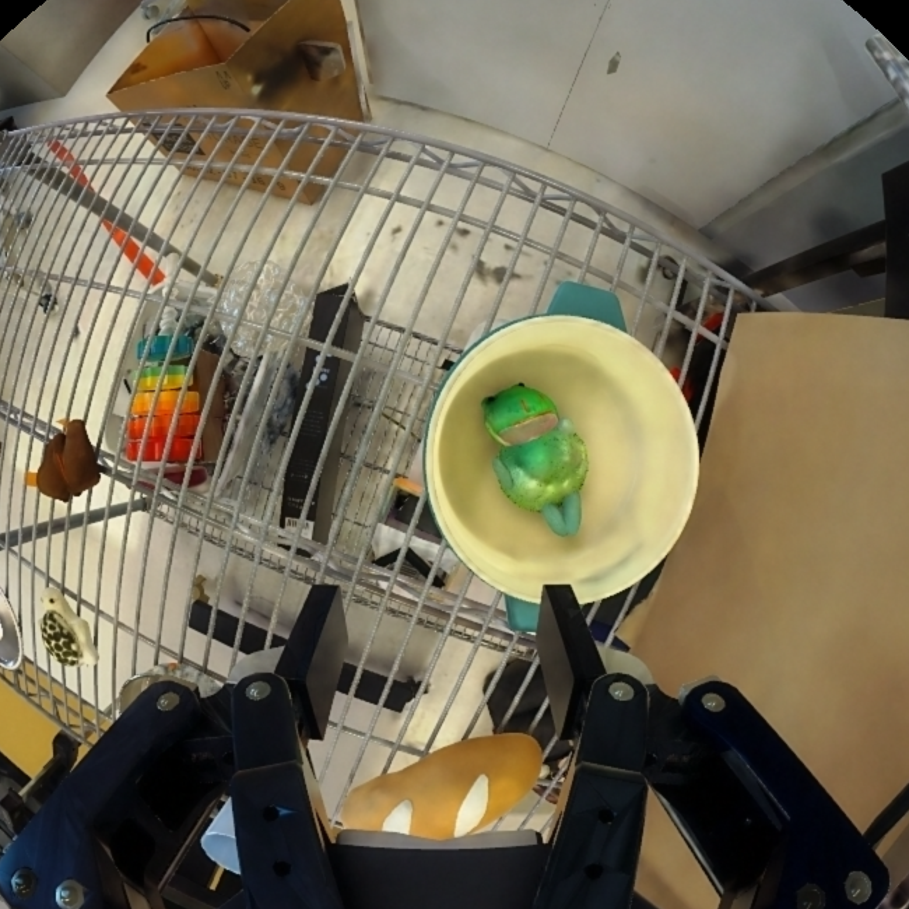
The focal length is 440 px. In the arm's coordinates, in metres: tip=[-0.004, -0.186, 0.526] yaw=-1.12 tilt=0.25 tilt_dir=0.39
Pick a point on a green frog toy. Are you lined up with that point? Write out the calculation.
Green frog toy: at (541, 460)
Where the gripper would land: (438, 471)
Offset right in the image ≈ 0.048 m
Offset up in the image ≈ 0.037 m
Image right, in the arm's axes = (cos(yaw), sin(yaw)) = (cos(-1.12), sin(-1.12)) = (0.436, -0.900)
Image up, in the arm's axes = (-sin(yaw), cos(yaw)) = (0.900, 0.436)
Move = offset right × image right + offset up × image up = 0.048 × (0.436, -0.900) + 0.037 × (0.900, 0.436) = (0.054, -0.027) m
Goal = tip + move = (-0.004, -0.186) + (0.054, -0.027) = (0.050, -0.213) m
Length of the move = √(0.054² + (-0.027)²) = 0.060 m
Lined up (within 0.02 m)? 0.060 ≥ 0.02, so no
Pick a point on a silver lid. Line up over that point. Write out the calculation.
Silver lid: at (2, 631)
Where the gripper would land: (438, 471)
Offset right in the image ≈ -0.397 m
Offset up in the image ≈ -0.101 m
Image right, in the arm's axes = (cos(yaw), sin(yaw)) = (cos(-1.12), sin(-1.12)) = (0.436, -0.900)
Image up, in the arm's axes = (-sin(yaw), cos(yaw)) = (0.900, 0.436)
Move = offset right × image right + offset up × image up = -0.397 × (0.436, -0.900) + (-0.101) × (0.900, 0.436) = (-0.264, 0.313) m
Goal = tip + move = (-0.004, -0.186) + (-0.264, 0.313) = (-0.268, 0.127) m
Length of the move = √((-0.264)² + 0.313²) = 0.409 m
Lined up before the move (within 0.02 m)? 0.409 ≥ 0.02, so no
